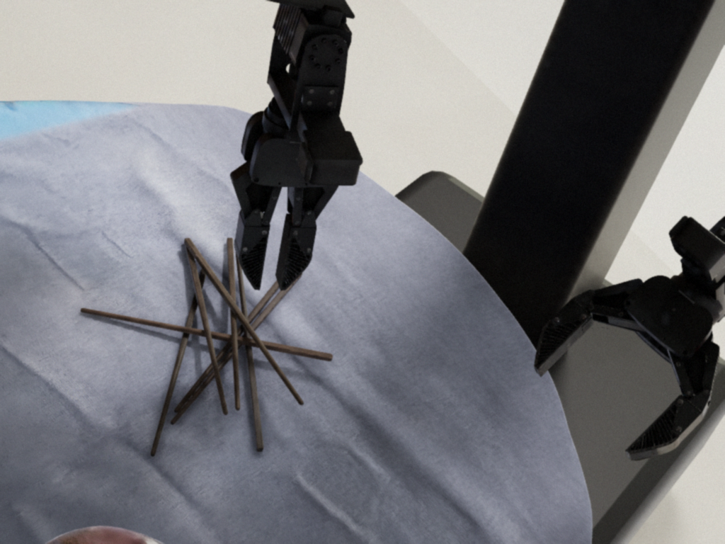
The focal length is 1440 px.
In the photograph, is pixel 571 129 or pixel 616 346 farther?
pixel 616 346

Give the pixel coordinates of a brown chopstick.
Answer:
(201, 258)

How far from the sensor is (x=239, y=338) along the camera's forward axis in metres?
1.410

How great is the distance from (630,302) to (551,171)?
1.361 ft

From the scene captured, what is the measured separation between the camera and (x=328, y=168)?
45.86 inches

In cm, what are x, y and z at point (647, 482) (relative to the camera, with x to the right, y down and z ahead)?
(37.1, 27.4, 187.3)

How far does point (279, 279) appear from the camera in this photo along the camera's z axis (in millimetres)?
1364

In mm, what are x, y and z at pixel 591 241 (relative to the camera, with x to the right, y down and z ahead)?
(269, -36, 1690)

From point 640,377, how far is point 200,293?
0.790m

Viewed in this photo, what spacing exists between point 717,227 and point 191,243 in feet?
1.762

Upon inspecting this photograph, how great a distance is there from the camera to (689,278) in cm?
127.8

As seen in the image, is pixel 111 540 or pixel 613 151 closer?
pixel 111 540

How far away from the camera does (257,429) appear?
1.347 meters

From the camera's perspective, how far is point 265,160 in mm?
1261

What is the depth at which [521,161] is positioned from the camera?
1.688 metres

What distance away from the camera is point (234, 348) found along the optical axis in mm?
1389

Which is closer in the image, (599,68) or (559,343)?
(559,343)

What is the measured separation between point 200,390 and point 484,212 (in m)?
0.531
